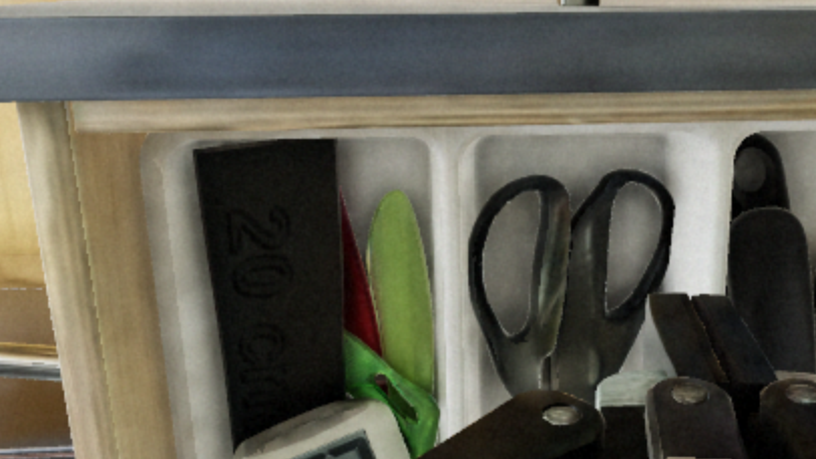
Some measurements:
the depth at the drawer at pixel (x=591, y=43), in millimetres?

Somewhere near 219 mm.

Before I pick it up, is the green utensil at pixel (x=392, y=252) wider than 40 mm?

No

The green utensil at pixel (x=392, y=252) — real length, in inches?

It's about 3.1 in long.

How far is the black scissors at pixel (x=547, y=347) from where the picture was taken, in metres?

The depth is 0.338 m.

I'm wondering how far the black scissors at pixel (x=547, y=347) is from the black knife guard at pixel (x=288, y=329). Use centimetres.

I'd say 9.7 cm.

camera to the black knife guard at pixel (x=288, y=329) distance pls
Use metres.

0.330 m, roughly.

